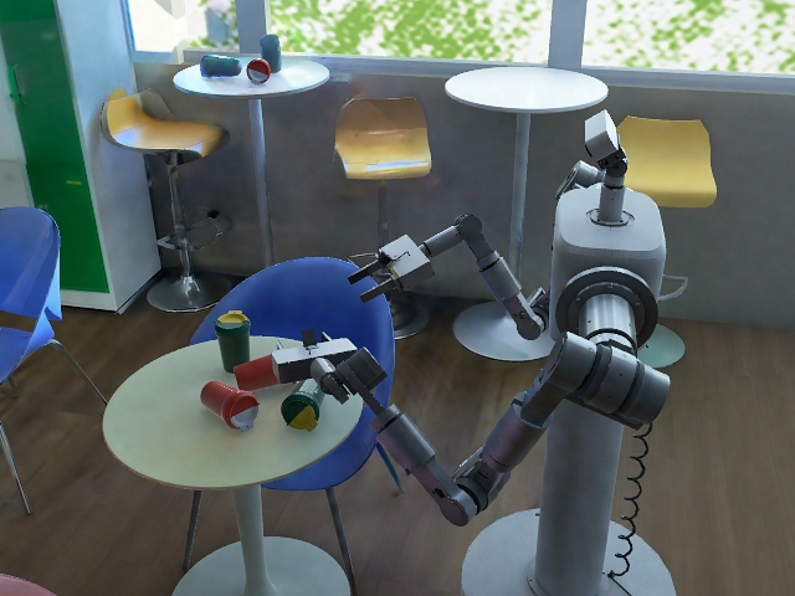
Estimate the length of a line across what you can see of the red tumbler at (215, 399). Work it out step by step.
True size ≈ 6.9 cm
Opposite edges: (210, 410), (224, 383)
Apparent size = √((224 − 210)² + (410 − 383)²) = 30 px
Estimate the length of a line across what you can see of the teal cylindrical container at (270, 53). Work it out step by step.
True size ≈ 14.6 cm
Opposite edges: (268, 33), (273, 73)
Apparent size = √((273 − 268)² + (73 − 33)²) = 40 px
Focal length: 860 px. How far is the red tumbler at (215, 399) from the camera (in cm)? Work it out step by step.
Distance from the camera = focal length × true size / apparent size = 860 × 6.9 / 30 = 197.8 cm
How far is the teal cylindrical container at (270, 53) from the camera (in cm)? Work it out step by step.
Distance from the camera = focal length × true size / apparent size = 860 × 14.6 / 40 = 313.9 cm
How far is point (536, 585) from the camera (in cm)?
205.0
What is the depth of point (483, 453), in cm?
151.0
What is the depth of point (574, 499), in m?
1.858
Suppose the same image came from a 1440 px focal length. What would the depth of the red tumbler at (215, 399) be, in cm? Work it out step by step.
Distance from the camera = focal length × true size / apparent size = 1440 × 6.9 / 30 = 331.2 cm
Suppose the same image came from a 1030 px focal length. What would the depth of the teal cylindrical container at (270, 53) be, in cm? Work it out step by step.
Distance from the camera = focal length × true size / apparent size = 1030 × 14.6 / 40 = 375.9 cm
